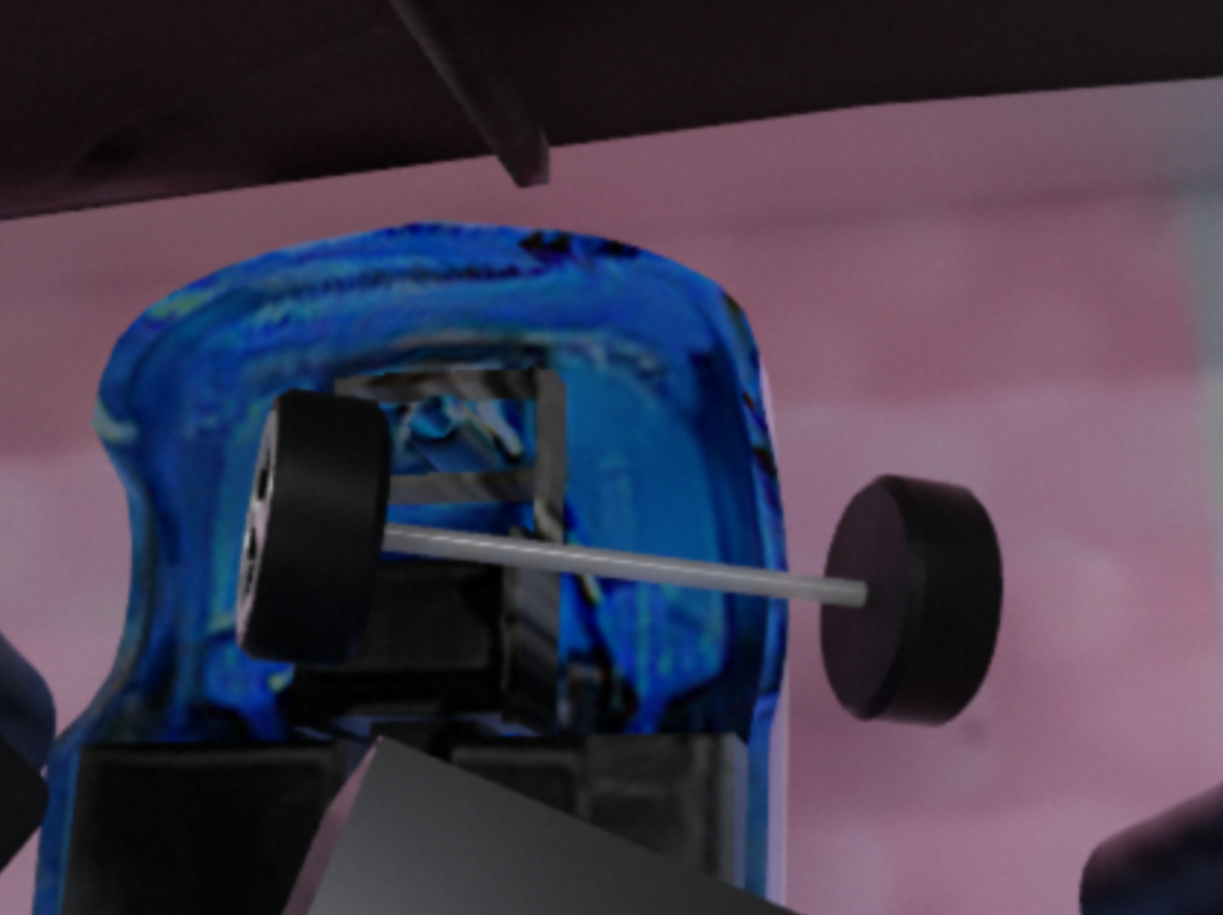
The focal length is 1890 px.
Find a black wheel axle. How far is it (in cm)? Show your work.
Location: (928, 564)
Edges: (247, 520), (999, 628)
Span in pixels = √((999 - 247)² + (628 - 520)²) = 760 px
True span ≈ 5.7 cm
Depth = focal length · true span / span in pixels = 1890 · 5.7 / 760 = 14.2 cm
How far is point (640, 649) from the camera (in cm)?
15.6
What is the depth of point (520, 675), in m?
0.141
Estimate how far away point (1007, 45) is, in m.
0.169
